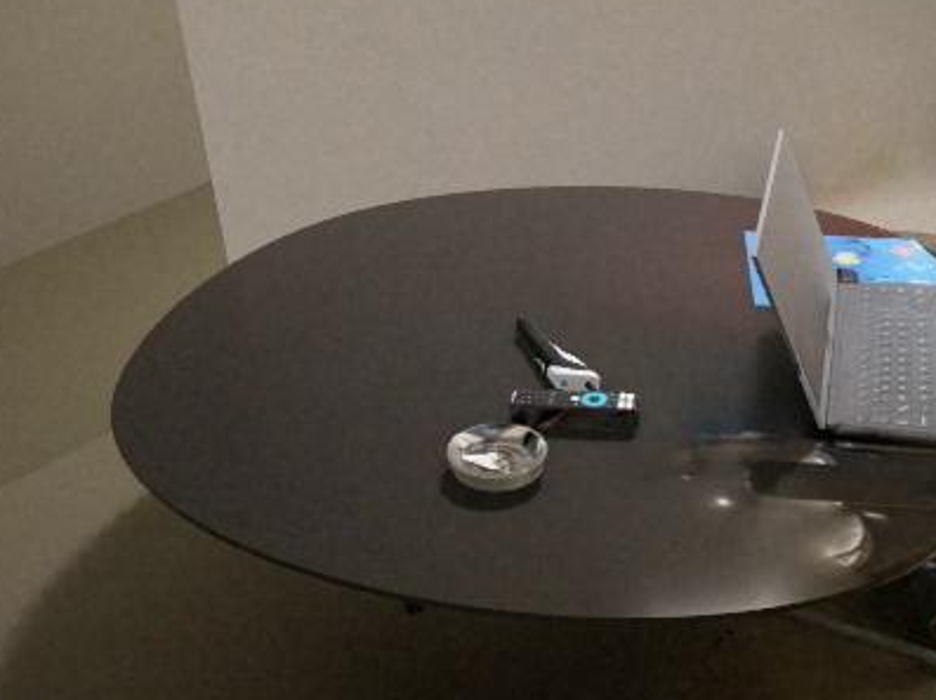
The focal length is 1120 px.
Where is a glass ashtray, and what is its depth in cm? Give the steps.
Location: (501, 460)
Edges: (448, 456), (546, 456)
Size in the image = 546 - 448 = 98 px
Actual size: about 10.1 cm
Distance = focal length * actual size / size in the image = 1120 * 10.1 / 98 = 115.4 cm
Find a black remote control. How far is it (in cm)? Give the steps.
Location: (609, 406)
Edges: (509, 407), (640, 412)
Size in the image = sqrt((640 - 509)^2 + (412 - 407)^2) = 131 px
Actual size: about 13.9 cm
Distance = focal length * actual size / size in the image = 1120 * 13.9 / 131 = 118.8 cm
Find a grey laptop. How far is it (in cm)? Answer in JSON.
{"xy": [915, 345], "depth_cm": 124.0}
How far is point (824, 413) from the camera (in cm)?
116.4
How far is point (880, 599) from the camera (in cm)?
139.1
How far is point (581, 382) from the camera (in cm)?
127.4
